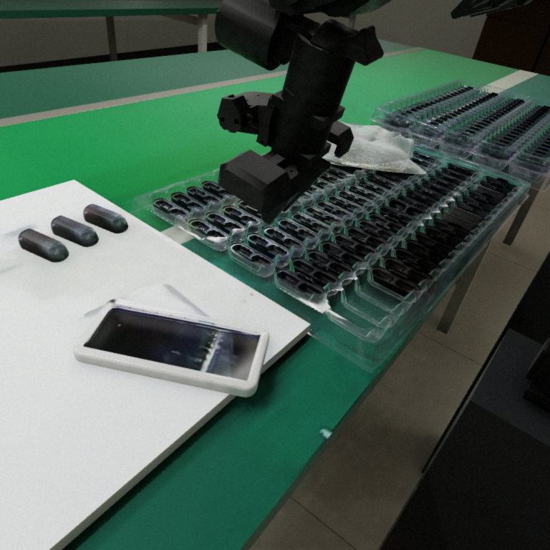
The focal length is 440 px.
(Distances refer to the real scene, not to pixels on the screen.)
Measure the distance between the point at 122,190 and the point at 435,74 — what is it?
57.58 inches

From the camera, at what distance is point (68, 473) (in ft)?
1.015

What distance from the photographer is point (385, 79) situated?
1520 millimetres

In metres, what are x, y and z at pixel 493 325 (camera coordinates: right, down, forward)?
(0.855, 0.197, 1.707)

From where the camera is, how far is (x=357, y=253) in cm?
57.8

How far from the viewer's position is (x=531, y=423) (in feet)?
1.329

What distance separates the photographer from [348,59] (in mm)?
373

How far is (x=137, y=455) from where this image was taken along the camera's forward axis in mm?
325

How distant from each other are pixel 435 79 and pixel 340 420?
1.589 metres

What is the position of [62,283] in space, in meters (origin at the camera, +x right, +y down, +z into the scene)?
(-0.228, 0.009, 0.469)

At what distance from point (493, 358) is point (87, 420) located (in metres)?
0.403

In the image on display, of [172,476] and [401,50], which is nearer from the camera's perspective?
[172,476]

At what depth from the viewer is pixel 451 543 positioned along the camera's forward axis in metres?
0.523

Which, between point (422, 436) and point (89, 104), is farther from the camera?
point (422, 436)

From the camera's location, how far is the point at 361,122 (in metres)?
1.090

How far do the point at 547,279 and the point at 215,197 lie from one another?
0.593 meters

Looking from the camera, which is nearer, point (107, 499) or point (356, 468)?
point (107, 499)
